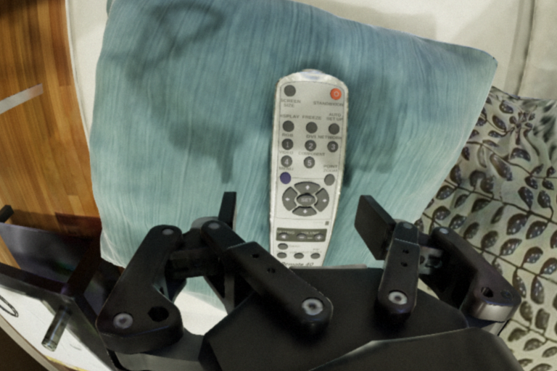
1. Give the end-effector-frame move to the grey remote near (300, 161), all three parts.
2 mm right, then 23 mm up, then 11 mm forward.
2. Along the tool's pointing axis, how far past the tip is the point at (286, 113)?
14 mm.
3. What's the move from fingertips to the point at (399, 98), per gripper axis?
72 mm right, then 66 mm up, then 22 mm forward.
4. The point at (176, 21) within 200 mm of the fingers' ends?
Yes.
